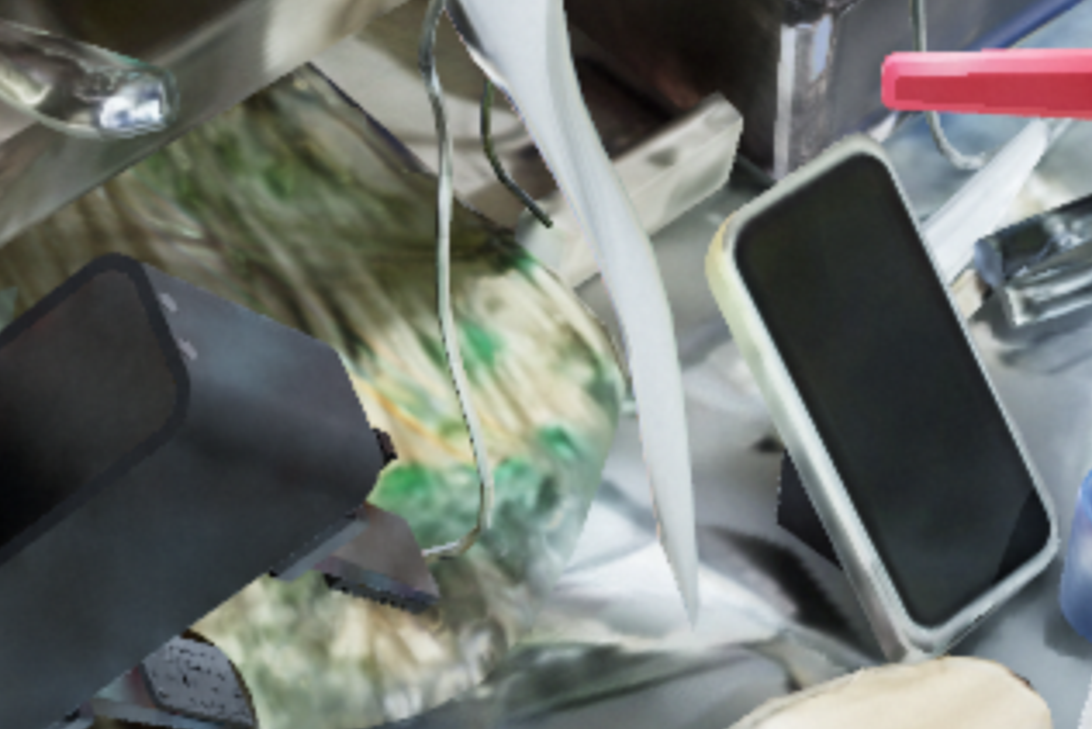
1. From this vantage point, how far off is the black phone at (844, 236)?
116.7 cm
2. From the black phone at (844, 236), how far is the pinkish-red handle at (958, 91)?
30.7 cm
3. What's the biggest dimension of the black phone at (844, 236)?
15.6 cm
